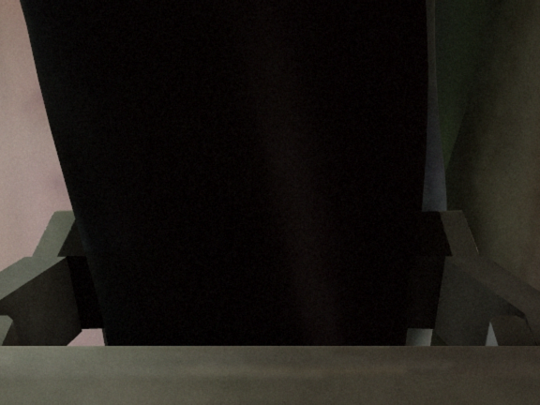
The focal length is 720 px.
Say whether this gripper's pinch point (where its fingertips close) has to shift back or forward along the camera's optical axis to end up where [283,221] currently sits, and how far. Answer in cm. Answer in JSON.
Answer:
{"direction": "back", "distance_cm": 3.5}

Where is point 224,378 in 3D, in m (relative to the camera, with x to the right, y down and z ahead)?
(-0.006, 0.023, 0.092)

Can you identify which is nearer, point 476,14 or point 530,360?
point 530,360

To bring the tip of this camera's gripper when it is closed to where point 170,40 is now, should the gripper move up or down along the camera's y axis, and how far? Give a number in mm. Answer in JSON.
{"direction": "up", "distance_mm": 27}

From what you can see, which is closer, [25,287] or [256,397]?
[256,397]

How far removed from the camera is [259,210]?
0.11 m

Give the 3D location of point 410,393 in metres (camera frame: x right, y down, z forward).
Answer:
(0.018, 0.024, 0.090)

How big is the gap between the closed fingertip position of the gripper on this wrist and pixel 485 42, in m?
0.06

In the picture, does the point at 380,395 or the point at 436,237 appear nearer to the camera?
the point at 380,395

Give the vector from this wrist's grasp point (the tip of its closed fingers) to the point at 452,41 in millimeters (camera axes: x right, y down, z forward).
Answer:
(45, -44, 17)

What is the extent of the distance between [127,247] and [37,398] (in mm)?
31

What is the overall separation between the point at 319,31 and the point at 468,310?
59mm

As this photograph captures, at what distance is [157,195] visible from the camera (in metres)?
0.11

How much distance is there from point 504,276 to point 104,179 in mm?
68

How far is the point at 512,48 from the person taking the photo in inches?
5.88

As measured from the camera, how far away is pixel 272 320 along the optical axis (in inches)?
4.86

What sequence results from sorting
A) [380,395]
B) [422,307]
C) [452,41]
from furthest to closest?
1. [452,41]
2. [422,307]
3. [380,395]

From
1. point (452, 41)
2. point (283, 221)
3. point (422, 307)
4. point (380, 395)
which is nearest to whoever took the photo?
point (380, 395)

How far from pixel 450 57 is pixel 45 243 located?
0.328 ft

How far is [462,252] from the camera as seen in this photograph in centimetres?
12.9

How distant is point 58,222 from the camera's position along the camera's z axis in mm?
139

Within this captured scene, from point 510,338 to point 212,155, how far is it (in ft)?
0.17

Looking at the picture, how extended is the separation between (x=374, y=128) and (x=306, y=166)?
1.2 cm

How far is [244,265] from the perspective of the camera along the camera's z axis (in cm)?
11.7

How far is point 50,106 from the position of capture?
0.336 feet

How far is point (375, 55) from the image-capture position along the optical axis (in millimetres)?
102

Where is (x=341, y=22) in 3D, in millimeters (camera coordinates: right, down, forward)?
(10, -25, 98)
